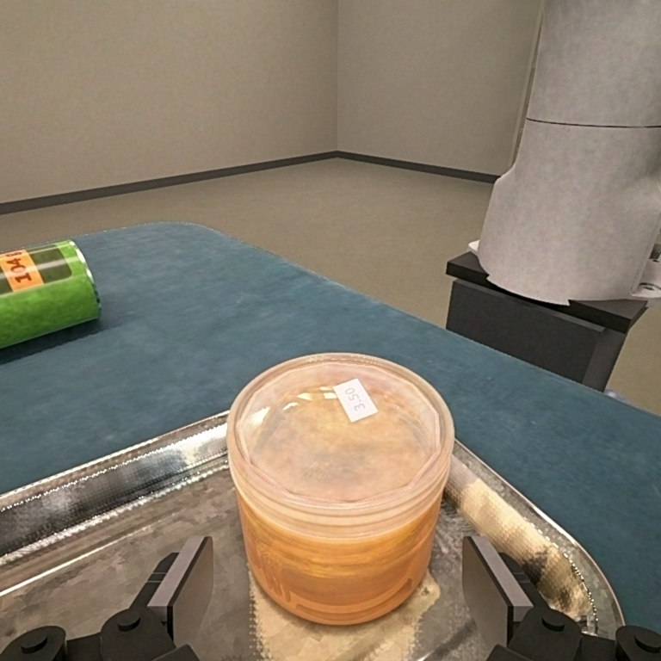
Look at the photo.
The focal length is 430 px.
From the fingertips, the distance to pixel (557, 279) comes to 318 mm.
Measured against pixel (237, 608) and pixel (559, 150), the gripper tips sit closer to pixel (237, 608).
